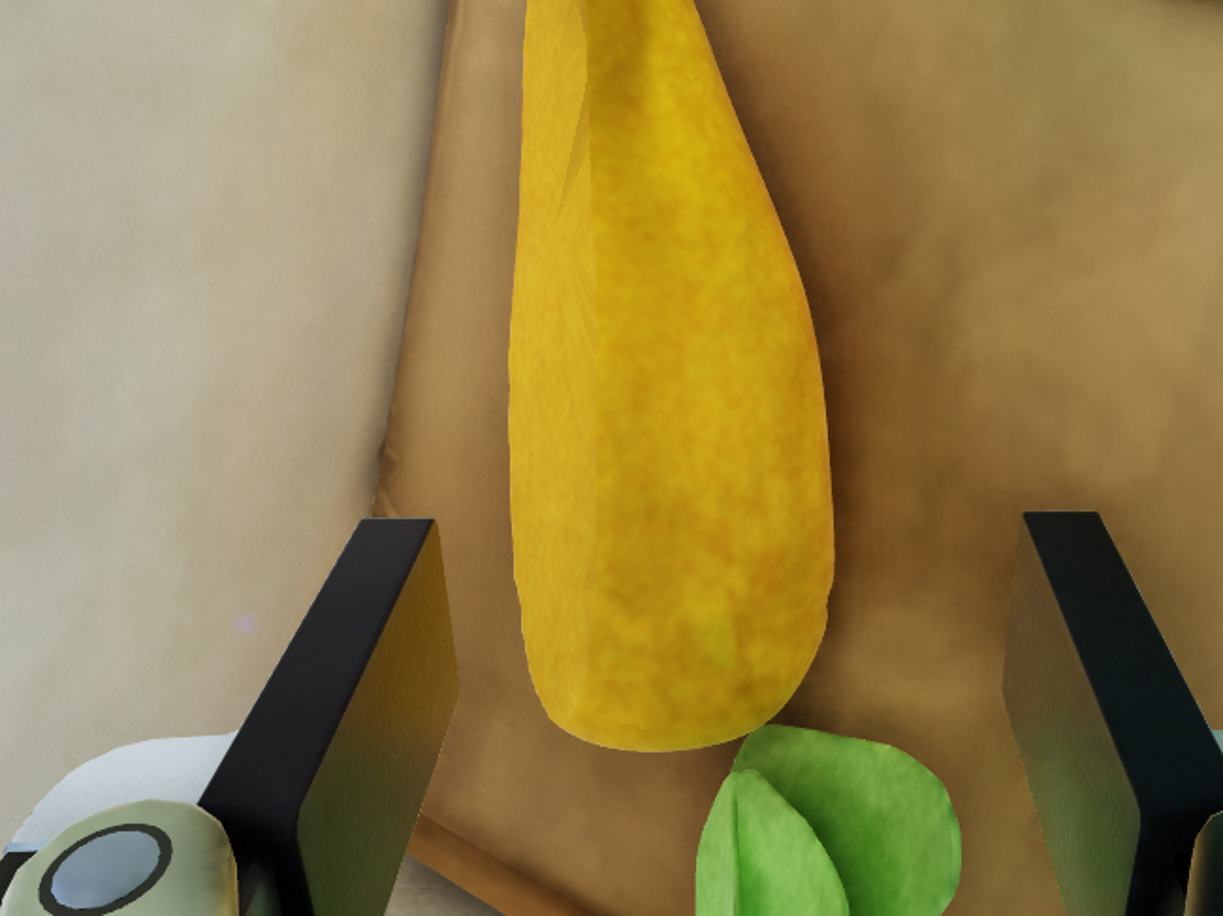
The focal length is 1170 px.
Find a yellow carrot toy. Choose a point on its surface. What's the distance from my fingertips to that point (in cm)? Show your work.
Where the fingertips would meet: pixel (731, 591), depth ~ 11.7 cm
Yellow carrot toy: pixel (674, 251), depth ~ 12.3 cm
Ahead = object depth - fingertip depth = 12.3 - 11.7 = 0.6 cm
Right of the fingertips ~ -0.6 cm
Down from the fingertips ~ -3.5 cm
Straight-line distance = sqrt(ahead**2 + right**2 + down**2) = sqrt(0.6**2 + (-0.6)**2 + (-3.5)**2) = 3.6 cm
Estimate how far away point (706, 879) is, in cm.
13.6
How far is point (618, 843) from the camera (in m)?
0.173
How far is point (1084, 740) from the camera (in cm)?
8.7
